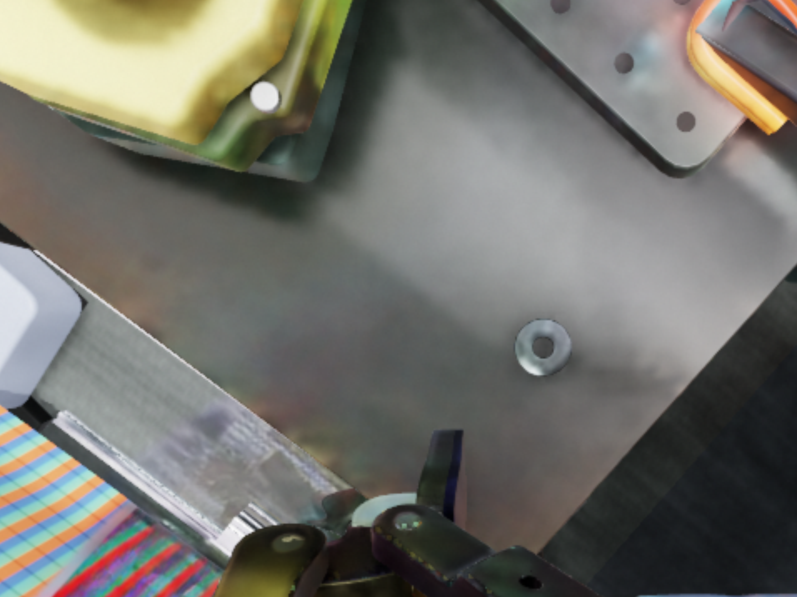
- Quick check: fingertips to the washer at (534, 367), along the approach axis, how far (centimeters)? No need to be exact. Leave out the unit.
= 6
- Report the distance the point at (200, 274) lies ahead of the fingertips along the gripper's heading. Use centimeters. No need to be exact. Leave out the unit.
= 7
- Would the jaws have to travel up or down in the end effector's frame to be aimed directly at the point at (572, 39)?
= up
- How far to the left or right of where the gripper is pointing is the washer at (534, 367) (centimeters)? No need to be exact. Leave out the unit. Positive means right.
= -2
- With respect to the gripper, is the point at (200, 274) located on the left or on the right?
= left
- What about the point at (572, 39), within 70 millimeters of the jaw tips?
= No
